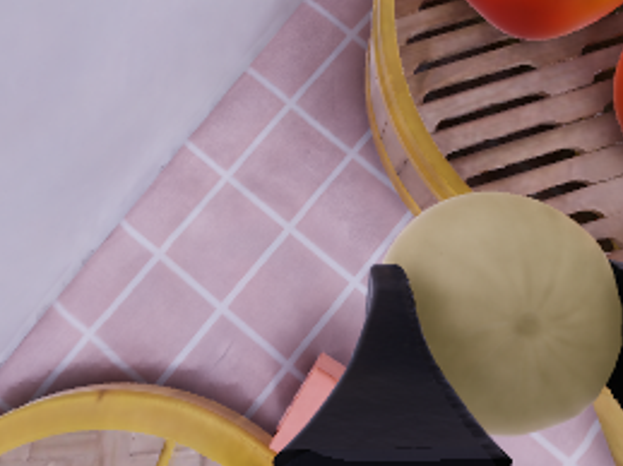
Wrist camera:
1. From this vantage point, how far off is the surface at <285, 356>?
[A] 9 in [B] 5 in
A
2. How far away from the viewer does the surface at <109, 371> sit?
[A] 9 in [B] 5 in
A
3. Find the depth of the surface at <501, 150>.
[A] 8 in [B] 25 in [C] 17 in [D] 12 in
A
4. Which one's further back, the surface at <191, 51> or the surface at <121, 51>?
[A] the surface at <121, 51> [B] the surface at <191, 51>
B
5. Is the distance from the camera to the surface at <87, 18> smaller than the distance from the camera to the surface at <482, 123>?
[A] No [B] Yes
B
